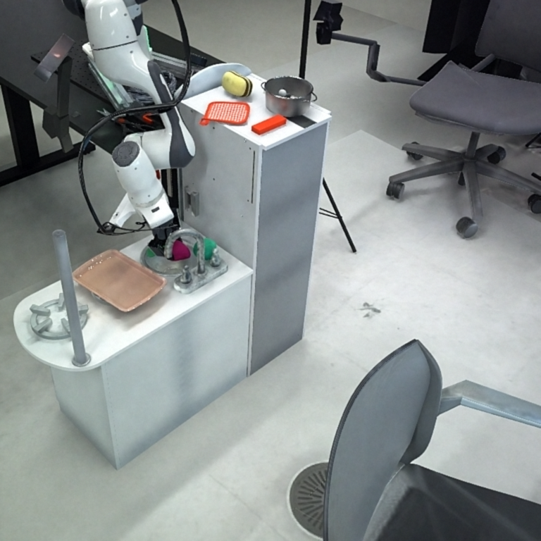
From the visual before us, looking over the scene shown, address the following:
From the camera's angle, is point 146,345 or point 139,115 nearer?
point 146,345

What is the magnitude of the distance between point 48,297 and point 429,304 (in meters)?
1.318

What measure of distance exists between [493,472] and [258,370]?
0.741m

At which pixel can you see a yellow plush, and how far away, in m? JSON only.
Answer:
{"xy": [229, 79], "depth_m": 1.754}

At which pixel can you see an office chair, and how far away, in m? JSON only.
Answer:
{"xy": [468, 104], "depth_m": 2.559}

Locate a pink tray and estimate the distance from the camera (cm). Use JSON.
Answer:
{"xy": [108, 273], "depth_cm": 175.8}

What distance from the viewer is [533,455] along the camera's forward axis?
196.3cm

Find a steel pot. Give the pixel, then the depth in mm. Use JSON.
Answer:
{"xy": [296, 89], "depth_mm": 1771}

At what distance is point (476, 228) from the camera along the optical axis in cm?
270.8

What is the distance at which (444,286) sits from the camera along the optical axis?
2501 mm

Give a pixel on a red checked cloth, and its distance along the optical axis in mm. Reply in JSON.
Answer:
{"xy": [243, 108], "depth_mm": 1715}

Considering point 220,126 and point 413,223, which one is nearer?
point 220,126

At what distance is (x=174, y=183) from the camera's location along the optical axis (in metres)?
2.150

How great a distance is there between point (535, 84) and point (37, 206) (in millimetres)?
2042

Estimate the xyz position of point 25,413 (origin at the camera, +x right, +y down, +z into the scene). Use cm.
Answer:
(-70.7, 41.4, 198.6)

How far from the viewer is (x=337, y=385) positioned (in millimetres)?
2123

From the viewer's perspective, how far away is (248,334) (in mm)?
2005

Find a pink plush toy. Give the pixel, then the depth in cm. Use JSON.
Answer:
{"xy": [180, 249], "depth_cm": 183.8}

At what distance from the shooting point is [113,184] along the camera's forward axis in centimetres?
291.1

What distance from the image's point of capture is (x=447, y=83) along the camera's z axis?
2.653m

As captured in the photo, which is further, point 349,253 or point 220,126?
point 349,253

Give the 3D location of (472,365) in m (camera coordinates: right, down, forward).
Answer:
(0.650, 0.305, 2.214)

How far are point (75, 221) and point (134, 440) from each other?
44.97 inches
